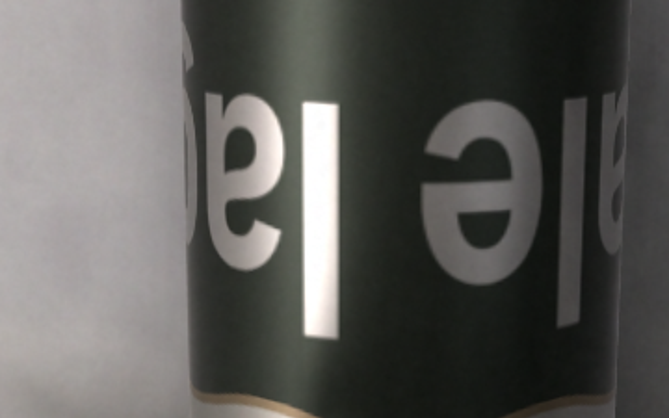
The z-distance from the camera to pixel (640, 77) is 8 in.
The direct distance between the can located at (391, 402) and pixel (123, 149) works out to 3 in.
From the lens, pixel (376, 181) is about 6 in away.
